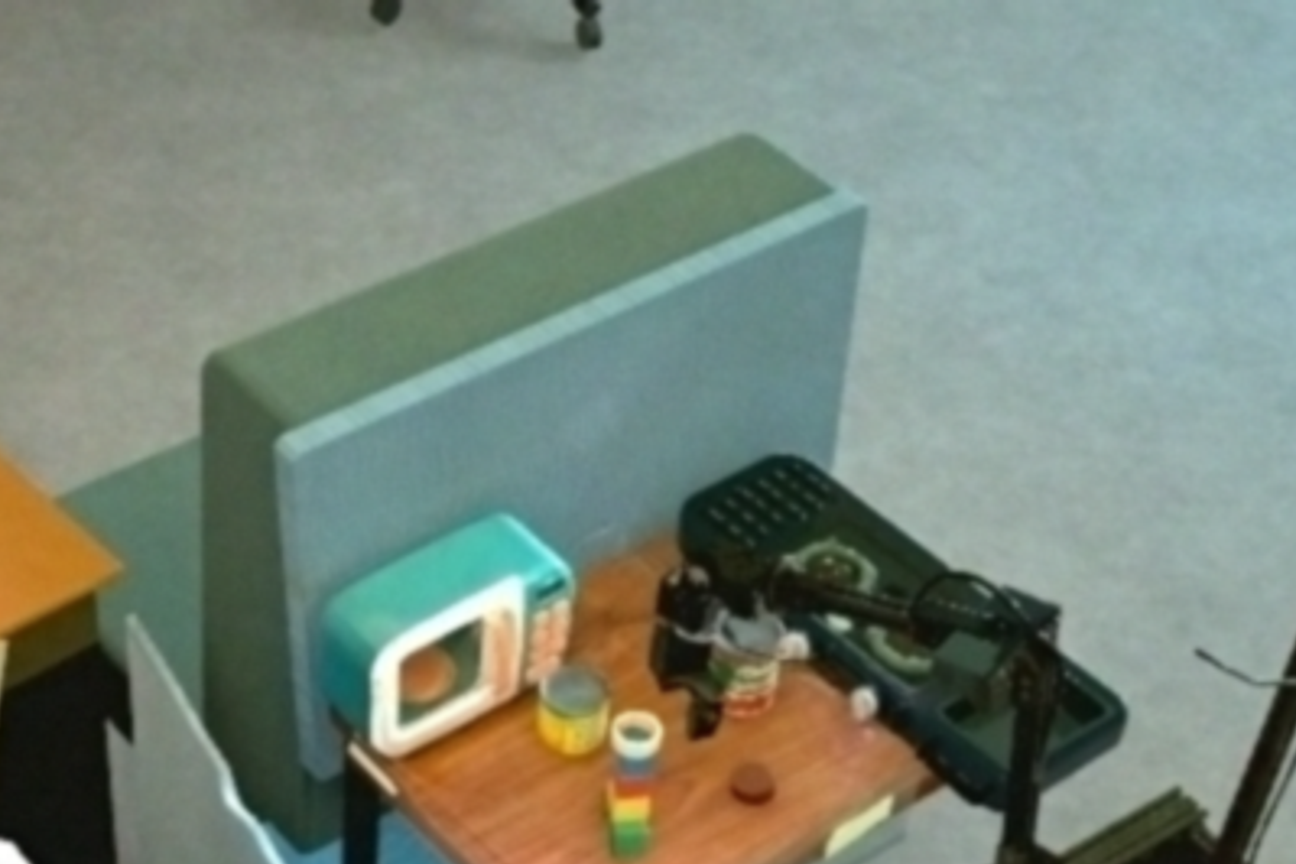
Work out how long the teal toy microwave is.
Probably 0.25 m.
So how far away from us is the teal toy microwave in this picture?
2.29 m or so.
